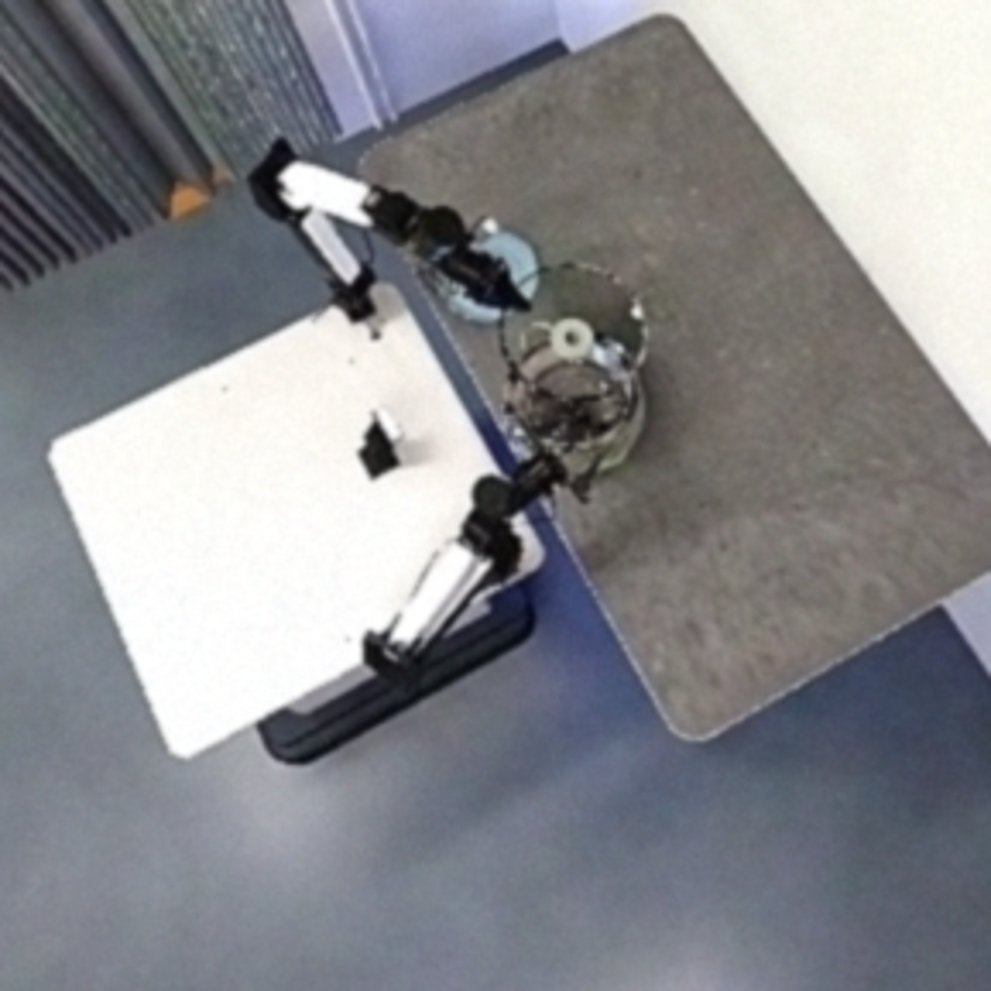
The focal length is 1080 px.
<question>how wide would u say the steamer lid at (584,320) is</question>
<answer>0.24 m.</answer>
